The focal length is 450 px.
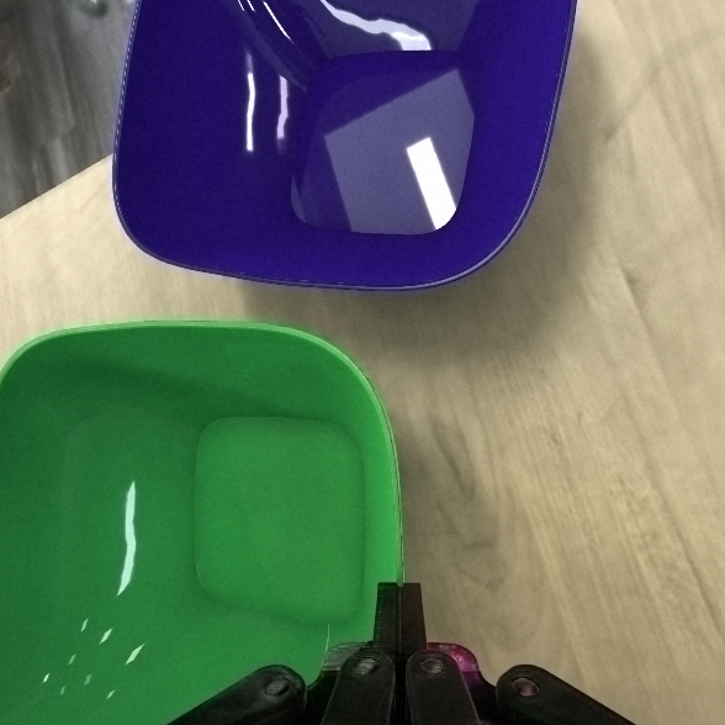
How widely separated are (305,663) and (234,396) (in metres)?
0.135

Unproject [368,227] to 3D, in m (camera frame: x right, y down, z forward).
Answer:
(0.004, -0.078, 0.257)

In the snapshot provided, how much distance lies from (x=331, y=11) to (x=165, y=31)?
89 mm

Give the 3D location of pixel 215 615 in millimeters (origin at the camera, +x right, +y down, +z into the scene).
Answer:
(-80, 138, 260)

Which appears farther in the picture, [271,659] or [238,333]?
[271,659]

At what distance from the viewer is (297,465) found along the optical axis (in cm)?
24.7

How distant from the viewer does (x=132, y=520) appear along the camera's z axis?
25.6cm

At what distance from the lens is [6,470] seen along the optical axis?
221mm

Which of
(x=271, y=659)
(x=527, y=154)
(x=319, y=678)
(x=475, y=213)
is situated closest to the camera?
(x=319, y=678)

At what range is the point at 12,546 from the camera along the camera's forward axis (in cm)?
22.4

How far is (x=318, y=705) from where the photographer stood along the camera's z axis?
9.8 cm

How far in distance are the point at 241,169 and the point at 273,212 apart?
2.8 centimetres

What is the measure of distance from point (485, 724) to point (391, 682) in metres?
0.020

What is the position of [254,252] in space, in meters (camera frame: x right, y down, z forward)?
(-0.055, -0.057, 0.235)

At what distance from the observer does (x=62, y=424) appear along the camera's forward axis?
0.234 meters

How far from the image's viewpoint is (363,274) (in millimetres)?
198

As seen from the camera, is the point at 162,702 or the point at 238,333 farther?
the point at 162,702

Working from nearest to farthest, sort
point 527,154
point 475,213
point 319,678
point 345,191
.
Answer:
point 319,678 < point 527,154 < point 475,213 < point 345,191

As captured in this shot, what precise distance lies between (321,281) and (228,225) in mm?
100

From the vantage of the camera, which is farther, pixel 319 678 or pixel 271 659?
pixel 271 659

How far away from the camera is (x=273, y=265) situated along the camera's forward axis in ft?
0.703

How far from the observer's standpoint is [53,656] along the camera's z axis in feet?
0.764

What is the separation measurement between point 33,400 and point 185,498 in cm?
9.2
